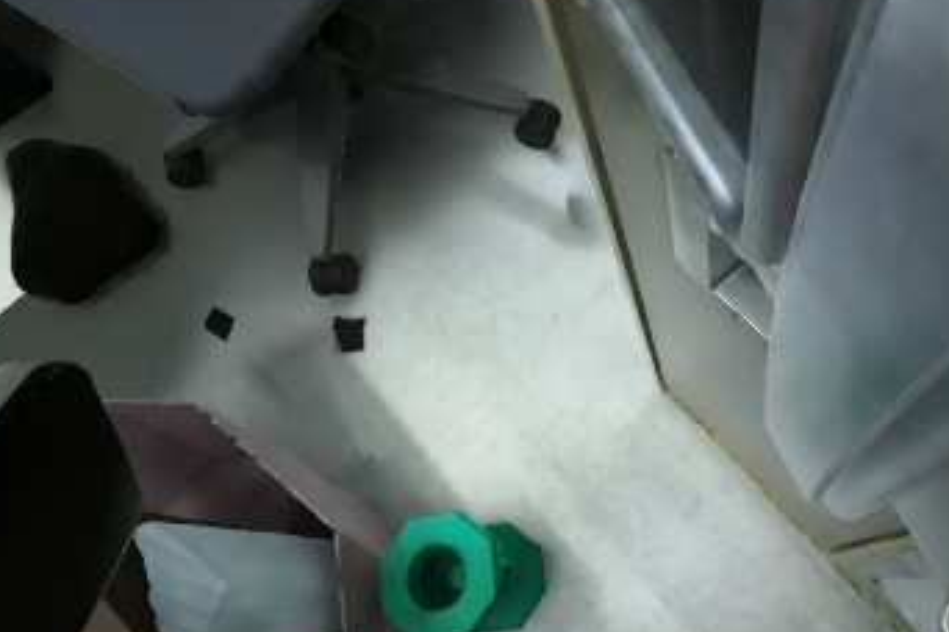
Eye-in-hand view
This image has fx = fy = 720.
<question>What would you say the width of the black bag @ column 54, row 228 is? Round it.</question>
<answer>approximately 23 cm</answer>
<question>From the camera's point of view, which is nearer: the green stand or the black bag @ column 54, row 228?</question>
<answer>the green stand</answer>
